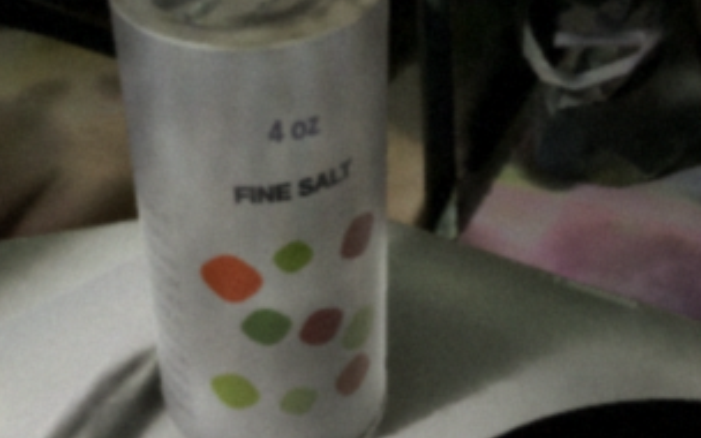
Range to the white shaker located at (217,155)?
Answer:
0.20 m
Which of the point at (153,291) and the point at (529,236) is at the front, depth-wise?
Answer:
the point at (153,291)
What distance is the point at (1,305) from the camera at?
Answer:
0.32 m
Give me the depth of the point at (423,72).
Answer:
1.54 m
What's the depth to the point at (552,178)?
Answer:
1.72 m
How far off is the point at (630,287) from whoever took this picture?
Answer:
1.58 m
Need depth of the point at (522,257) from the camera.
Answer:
1.62 m
